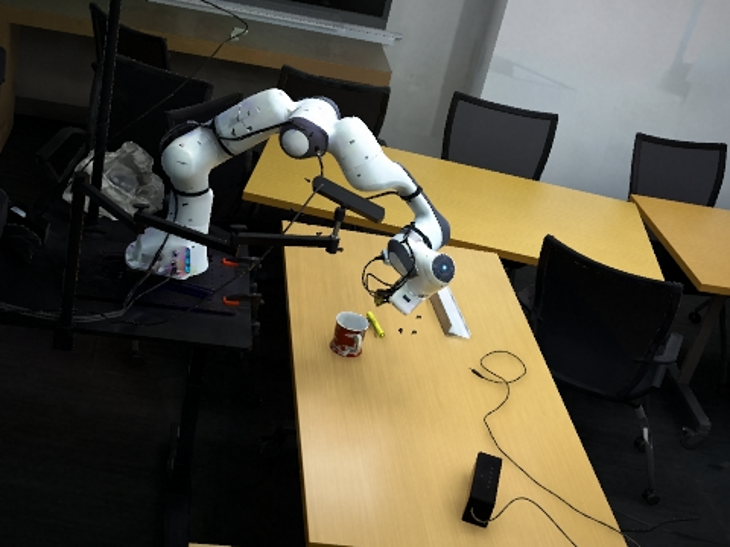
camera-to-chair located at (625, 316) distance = 11.4 feet
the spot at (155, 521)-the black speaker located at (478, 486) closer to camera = The black speaker located at (478, 486)
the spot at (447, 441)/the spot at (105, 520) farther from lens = The spot at (105, 520)
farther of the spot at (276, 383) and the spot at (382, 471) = The spot at (276, 383)
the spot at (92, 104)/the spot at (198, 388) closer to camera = The spot at (198, 388)
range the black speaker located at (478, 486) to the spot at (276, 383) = 5.6 feet
